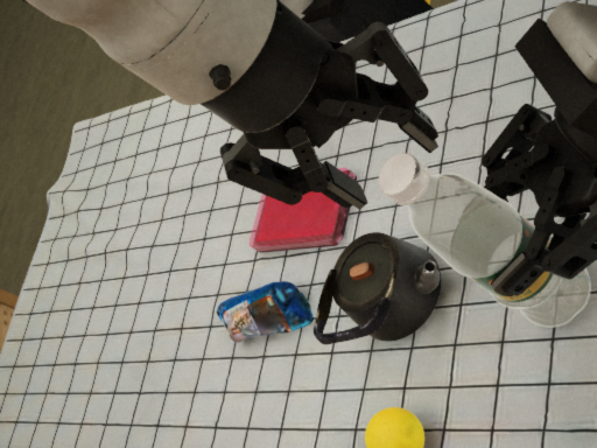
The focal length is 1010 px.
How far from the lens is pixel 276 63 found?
1.823ft

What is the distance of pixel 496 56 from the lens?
3.296 ft

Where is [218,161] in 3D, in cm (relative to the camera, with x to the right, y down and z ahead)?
(-9.9, -7.7, 124.4)

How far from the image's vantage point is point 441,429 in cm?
86.1

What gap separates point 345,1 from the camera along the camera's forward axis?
1243 millimetres

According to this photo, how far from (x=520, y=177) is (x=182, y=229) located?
0.574 m

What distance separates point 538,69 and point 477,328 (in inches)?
11.21

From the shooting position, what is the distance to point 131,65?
53.5 cm

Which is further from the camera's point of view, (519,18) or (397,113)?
(519,18)

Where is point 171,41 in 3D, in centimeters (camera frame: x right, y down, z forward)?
(-6.5, -9.3, 51.5)

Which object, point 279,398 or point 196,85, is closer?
point 196,85

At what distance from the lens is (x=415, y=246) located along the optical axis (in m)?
0.937

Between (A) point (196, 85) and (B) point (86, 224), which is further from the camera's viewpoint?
(B) point (86, 224)

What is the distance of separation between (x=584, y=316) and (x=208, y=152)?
0.594 m

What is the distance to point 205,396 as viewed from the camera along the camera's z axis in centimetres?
108.0

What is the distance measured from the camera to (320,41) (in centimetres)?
58.6

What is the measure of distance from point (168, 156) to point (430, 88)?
41.9 centimetres
